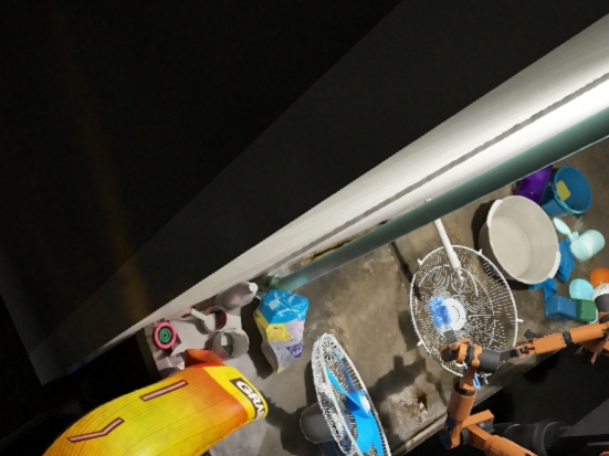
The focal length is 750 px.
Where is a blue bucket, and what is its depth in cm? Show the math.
Position in the image: (573, 204)
Edge pixels: (560, 216), (577, 169)
Span in pixels = √((577 − 560)² + (216 − 169)²) = 50 px
Physical span ≈ 18.5 cm
Depth = focal length × physical span ÷ span in pixels = 750 × 18.5 ÷ 50 = 277.5 cm
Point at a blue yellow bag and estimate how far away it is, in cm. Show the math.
Position in the image: (279, 328)
Edge pixels: (273, 369), (283, 290)
Span in pixels = √((283 − 273)² + (369 − 290)²) = 80 px
Physical span ≈ 21.7 cm
Depth = focal length × physical span ÷ span in pixels = 750 × 21.7 ÷ 80 = 203.4 cm
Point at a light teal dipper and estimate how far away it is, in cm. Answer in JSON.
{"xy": [585, 246], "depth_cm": 266.7}
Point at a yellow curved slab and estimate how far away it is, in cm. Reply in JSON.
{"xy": [160, 421], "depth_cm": 163.6}
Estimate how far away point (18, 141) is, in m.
1.887
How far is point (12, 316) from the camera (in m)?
2.681
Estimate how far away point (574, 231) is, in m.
2.744
